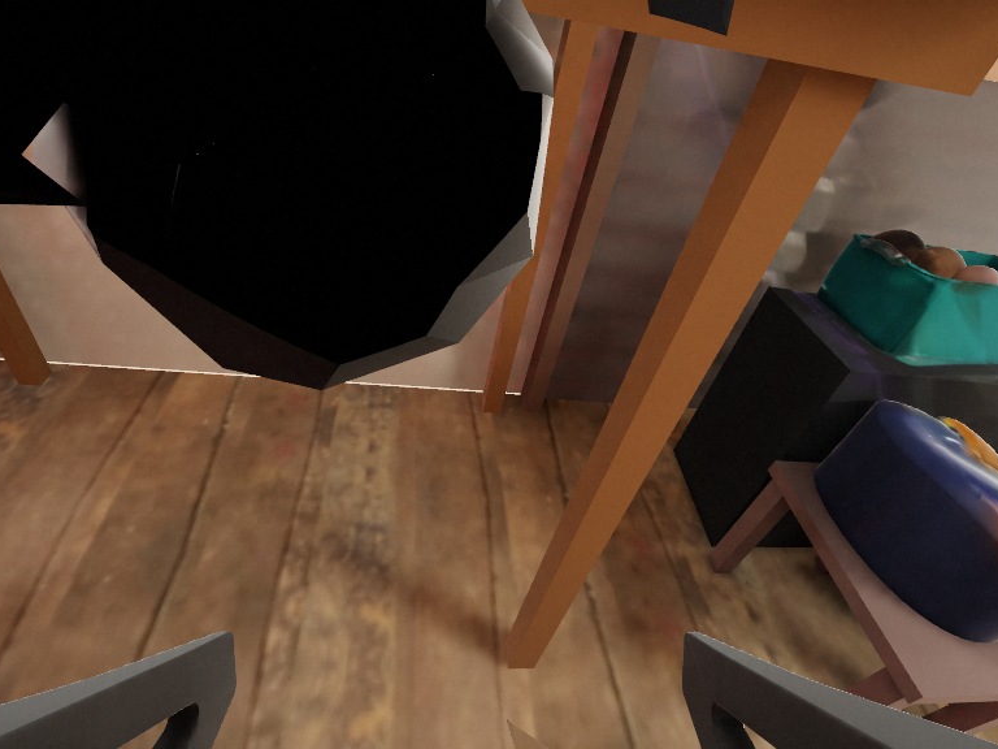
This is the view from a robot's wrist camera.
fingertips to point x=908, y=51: 34cm
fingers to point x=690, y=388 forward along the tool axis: 32cm
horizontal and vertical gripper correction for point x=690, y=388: 18cm to the right and 1cm up
